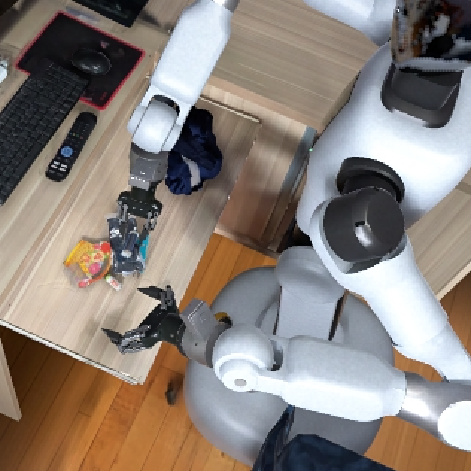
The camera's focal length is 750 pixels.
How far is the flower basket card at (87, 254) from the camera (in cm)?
169.2
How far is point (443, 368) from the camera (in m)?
1.125
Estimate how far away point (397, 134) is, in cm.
107.9
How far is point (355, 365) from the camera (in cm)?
113.2
